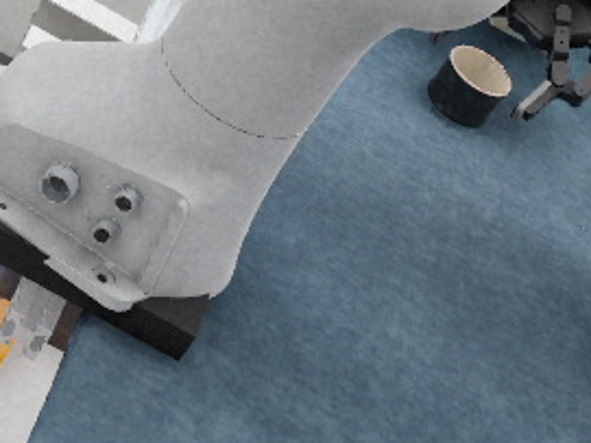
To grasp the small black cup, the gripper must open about 0.06 metres.
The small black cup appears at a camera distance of 1.94 metres.
